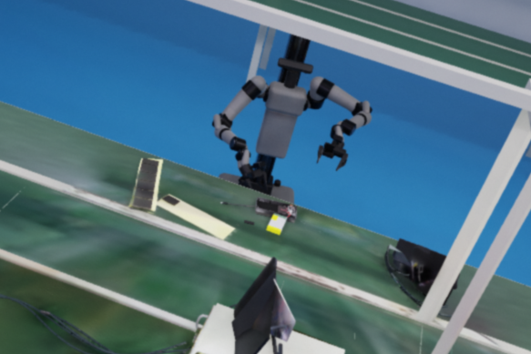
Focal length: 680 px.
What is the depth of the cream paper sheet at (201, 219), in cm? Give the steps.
True size ≈ 31.1 cm
Endpoints: (161, 198), (228, 233)
Apparent size = √((228 − 161)² + (233 − 198)²) = 76 px
Depth = focal length × true size / apparent size = 680 × 31.1 / 76 = 278.3 cm
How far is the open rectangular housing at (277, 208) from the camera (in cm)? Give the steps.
True size ≈ 17.4 cm
Endpoints: (256, 203), (296, 213)
Apparent size = √((296 − 256)² + (213 − 203)²) = 41 px
Depth = focal length × true size / apparent size = 680 × 17.4 / 41 = 288.6 cm
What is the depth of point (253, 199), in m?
2.84
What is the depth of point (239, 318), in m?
2.01
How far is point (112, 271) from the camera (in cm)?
231.0
